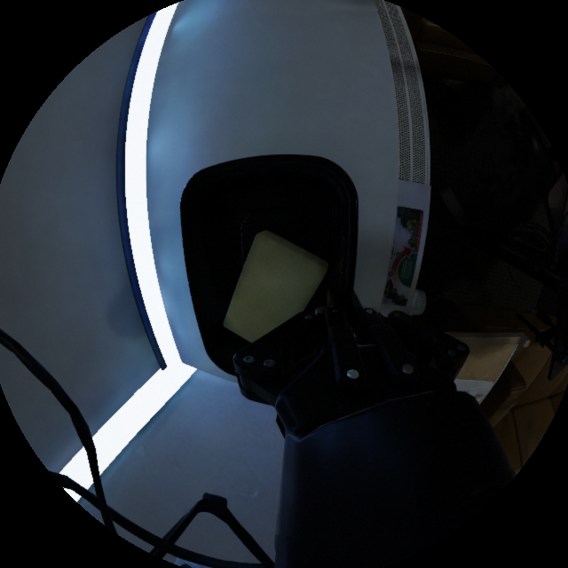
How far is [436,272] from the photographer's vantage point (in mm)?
874

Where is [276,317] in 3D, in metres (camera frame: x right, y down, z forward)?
(-0.007, 0.032, 0.195)

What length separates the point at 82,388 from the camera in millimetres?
182

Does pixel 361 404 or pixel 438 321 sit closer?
pixel 361 404

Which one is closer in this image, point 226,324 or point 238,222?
point 238,222

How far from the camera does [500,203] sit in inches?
23.84

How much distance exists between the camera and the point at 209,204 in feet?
0.59

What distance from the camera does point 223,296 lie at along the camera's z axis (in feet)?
0.75

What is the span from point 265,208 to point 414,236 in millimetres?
309

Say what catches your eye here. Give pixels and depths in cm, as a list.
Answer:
- pale yellow sponge (276, 276): 17.9 cm

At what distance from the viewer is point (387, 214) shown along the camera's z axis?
196 millimetres

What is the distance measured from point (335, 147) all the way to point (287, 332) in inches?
7.68

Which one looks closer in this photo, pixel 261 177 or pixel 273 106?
pixel 261 177

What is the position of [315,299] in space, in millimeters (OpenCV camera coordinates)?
(31, 15, 205)

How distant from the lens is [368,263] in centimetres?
22.3

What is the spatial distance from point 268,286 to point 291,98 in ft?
0.71

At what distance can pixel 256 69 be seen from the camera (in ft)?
0.52

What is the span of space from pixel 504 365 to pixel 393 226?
0.50 meters
